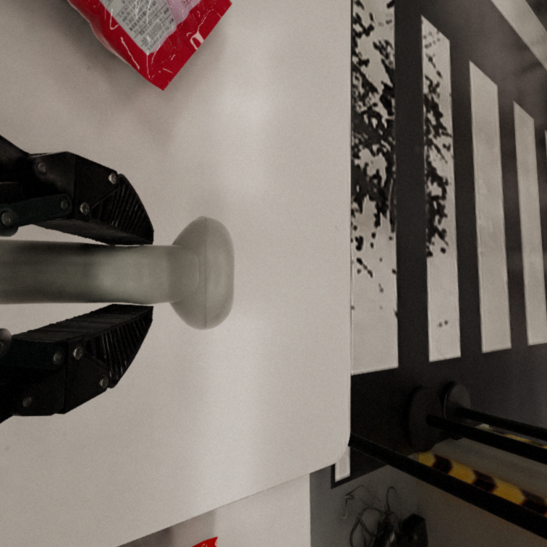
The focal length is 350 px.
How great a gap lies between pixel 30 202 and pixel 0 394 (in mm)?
58

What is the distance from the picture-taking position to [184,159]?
36.1 cm

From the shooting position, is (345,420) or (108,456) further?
(345,420)

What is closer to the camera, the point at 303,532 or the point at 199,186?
the point at 199,186

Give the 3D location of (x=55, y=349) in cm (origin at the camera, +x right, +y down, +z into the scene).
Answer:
(-7.3, 2.5, 11.4)

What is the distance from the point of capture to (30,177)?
0.100 m

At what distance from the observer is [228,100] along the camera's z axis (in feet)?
1.307

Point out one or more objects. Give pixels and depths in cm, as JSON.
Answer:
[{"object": "red snack bag", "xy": [142, 19], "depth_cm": 27.2}, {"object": "light grey barcode scanner", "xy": [97, 276], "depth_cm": 15.4}]

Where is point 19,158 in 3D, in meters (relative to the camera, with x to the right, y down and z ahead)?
(-0.080, -0.036, 0.100)

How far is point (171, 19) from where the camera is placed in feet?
0.971

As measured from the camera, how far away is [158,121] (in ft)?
1.119

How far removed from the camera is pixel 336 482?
166.8cm

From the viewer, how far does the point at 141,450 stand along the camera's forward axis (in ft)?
1.102

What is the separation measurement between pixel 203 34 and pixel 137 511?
47.0 centimetres

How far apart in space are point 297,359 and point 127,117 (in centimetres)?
34.8

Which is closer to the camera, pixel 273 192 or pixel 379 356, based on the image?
pixel 273 192

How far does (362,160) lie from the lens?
1841mm

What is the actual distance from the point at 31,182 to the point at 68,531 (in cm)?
31.7
